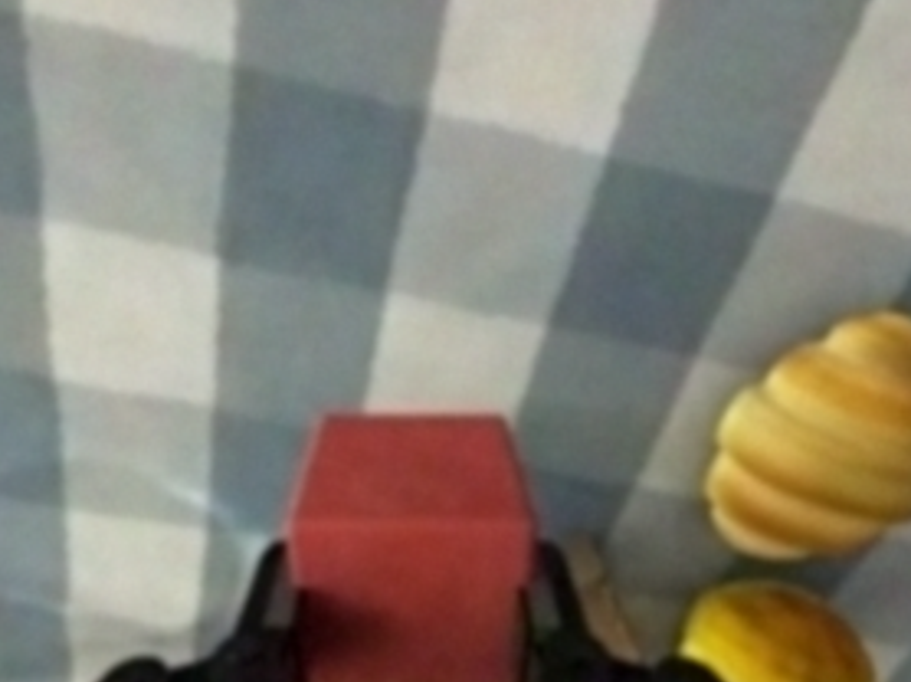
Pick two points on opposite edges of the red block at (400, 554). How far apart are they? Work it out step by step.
Actual span ≈ 4.8 cm
Opposite edges: (292, 554), (534, 554)
Apparent span = 534 - 292 = 242 px
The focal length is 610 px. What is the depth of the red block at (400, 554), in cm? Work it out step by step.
Distance from the camera = focal length × actual span / apparent span = 610 × 4.8 / 242 = 12.1 cm
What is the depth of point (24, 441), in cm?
22.2
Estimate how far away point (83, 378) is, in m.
0.210
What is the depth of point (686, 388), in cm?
21.3
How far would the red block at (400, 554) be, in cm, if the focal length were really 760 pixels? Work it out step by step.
Distance from the camera = focal length × actual span / apparent span = 760 × 4.8 / 242 = 15.1 cm
